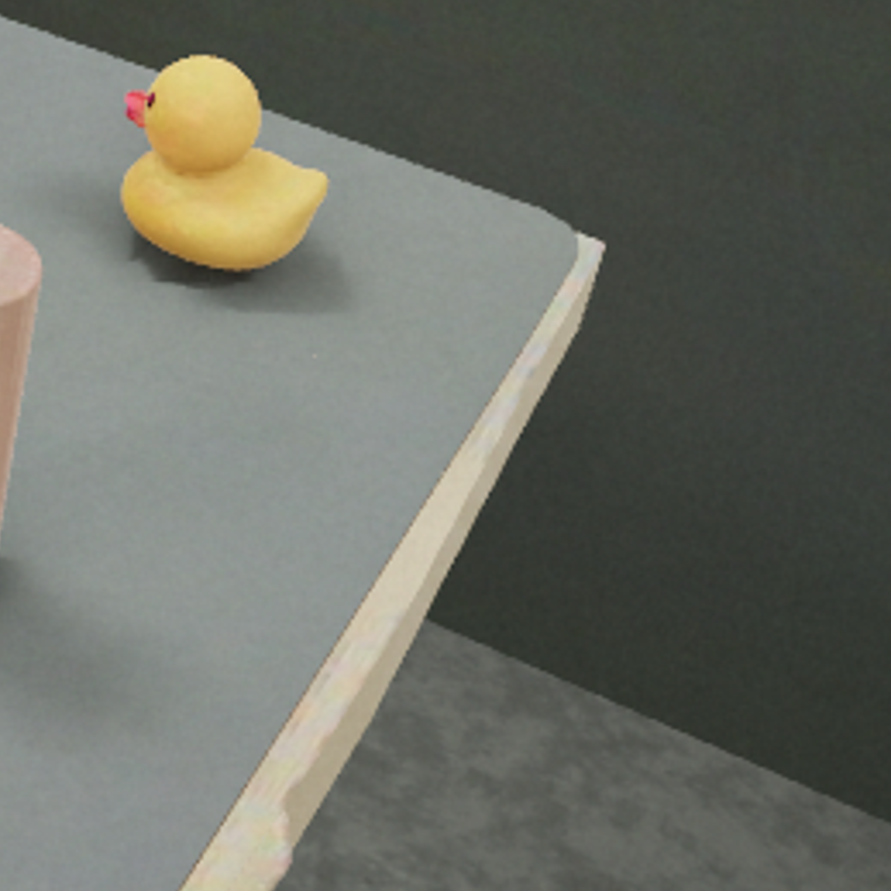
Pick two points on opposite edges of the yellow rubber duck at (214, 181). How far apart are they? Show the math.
True size ~ 7.7 cm
Endpoints: (142, 89), (276, 261)
Size in the image = sqrt((276 - 142)**2 + (261 - 89)**2) = 218 px
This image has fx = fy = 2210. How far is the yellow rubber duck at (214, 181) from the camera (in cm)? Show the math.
Depth = focal length * true size / size in the image = 2210 * 7.7 / 218 = 78.1 cm
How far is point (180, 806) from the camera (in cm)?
56.9
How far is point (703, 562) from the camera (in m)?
1.685
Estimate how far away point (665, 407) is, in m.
1.640
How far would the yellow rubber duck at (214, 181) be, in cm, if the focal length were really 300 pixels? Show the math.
Depth = focal length * true size / size in the image = 300 * 7.7 / 218 = 10.6 cm
